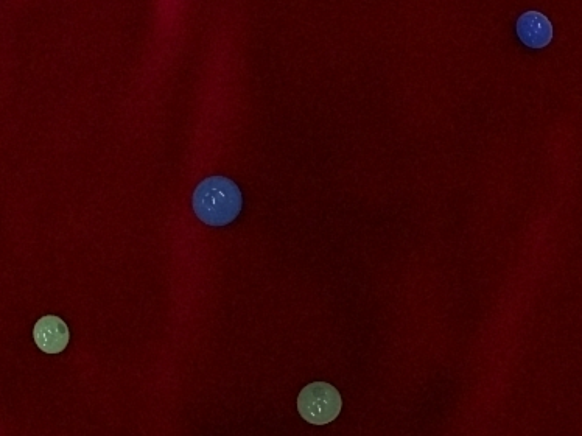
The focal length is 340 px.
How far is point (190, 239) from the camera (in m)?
0.099
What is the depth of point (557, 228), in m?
0.099
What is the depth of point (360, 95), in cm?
9.5
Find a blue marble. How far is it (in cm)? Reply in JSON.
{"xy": [210, 207], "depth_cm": 8.5}
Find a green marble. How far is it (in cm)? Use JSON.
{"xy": [312, 399], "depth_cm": 9.2}
